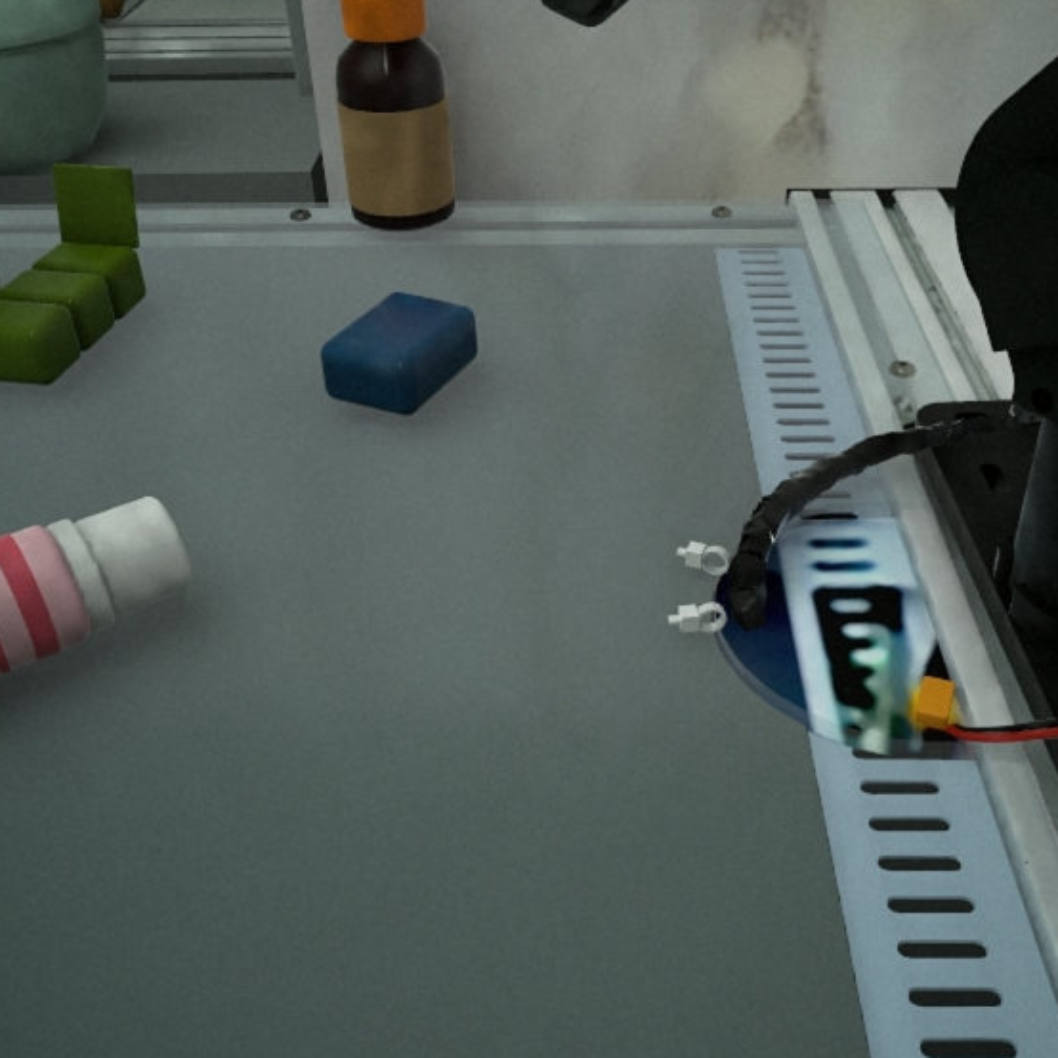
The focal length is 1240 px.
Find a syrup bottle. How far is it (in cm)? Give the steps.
Pixel: (417, 155)
Endpoints: (338, 113), (448, 105)
Span in the image = √((448 - 338)² + (113 - 105)²) = 110 px
Actual span ≈ 4.6 cm
Distance from the camera = focal length · actual span / span in the image = 1240 · 4.6 / 110 = 51.9 cm
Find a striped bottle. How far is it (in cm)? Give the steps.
Pixel: (23, 579)
Endpoints: (5, 535), (51, 655)
Span in the image = √((51 - 5)² + (655 - 535)²) = 129 px
Actual span ≈ 3.2 cm
Distance from the camera = focal length · actual span / span in the image = 1240 · 3.2 / 129 = 30.8 cm
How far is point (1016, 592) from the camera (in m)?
0.318
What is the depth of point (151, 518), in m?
0.318
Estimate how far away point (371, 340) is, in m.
0.411
